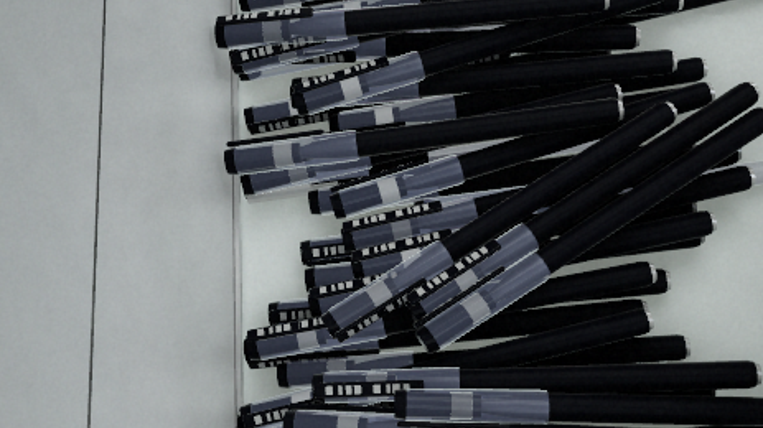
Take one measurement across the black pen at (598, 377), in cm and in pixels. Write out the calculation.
True span ≈ 14.9 cm
Endpoints: (311, 387), (760, 372)
Apparent span = √((760 − 311)² + (387 − 372)²) = 449 px
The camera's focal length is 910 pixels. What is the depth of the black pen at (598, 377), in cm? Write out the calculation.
Depth = focal length × true span ÷ apparent span = 910 × 14.9 ÷ 449 = 30.2 cm
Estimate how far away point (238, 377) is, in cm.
35.1
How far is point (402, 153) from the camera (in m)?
0.35
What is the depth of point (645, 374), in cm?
30.4
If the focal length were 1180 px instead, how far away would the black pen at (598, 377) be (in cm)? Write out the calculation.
Depth = focal length × true span ÷ apparent span = 1180 × 14.9 ÷ 449 = 39.2 cm
